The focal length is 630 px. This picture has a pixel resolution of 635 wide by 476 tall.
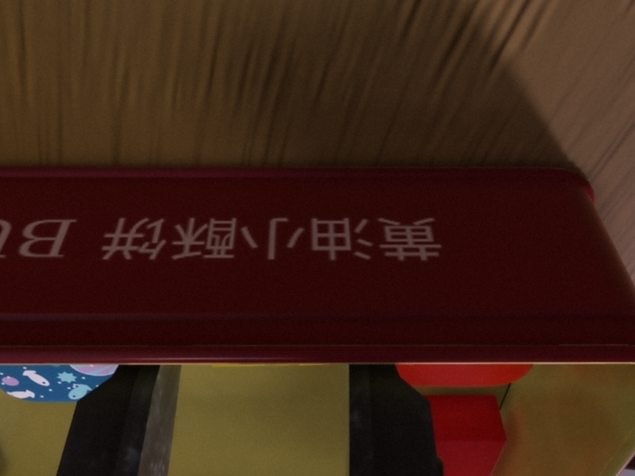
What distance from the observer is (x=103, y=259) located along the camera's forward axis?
0.423 feet

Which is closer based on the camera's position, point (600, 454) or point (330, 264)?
point (330, 264)

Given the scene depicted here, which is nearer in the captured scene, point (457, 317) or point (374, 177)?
point (457, 317)

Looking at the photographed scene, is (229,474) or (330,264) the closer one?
(330,264)

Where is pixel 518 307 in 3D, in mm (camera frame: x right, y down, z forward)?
(39, 13, 122)

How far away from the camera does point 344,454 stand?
25.1 cm

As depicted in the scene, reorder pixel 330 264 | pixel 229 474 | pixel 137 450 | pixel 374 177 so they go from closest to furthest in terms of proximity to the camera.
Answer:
pixel 137 450, pixel 330 264, pixel 374 177, pixel 229 474

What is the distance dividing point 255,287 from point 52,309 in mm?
39

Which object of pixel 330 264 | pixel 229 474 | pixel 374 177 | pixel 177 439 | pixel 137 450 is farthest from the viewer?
pixel 229 474

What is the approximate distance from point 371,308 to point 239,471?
16.8cm

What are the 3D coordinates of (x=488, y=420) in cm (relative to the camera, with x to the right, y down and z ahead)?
(5.8, 6.2, 21.3)

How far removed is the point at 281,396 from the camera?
0.220 metres

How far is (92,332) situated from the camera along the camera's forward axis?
0.117 meters

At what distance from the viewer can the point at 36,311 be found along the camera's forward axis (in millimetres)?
119

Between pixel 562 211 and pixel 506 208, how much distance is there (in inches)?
0.49

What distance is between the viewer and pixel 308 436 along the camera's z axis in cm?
24.0

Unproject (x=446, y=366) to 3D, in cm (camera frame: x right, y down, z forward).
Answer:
(3.6, 3.5, 17.4)

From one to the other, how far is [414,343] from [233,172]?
6.1 centimetres

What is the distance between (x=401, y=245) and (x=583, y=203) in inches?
1.83

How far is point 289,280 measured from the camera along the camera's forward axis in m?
0.126

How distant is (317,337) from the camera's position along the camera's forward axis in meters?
0.117

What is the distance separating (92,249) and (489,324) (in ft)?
0.269

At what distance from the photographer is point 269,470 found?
10.24 inches
